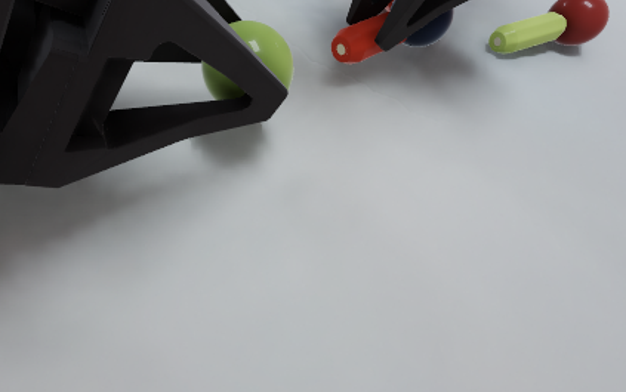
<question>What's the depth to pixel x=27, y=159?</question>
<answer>3.5in</answer>
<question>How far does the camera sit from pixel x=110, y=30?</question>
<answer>2.9in</answer>
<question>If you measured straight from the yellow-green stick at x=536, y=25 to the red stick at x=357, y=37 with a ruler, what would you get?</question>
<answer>5.5in</answer>
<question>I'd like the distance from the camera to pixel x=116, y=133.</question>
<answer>4.2in</answer>
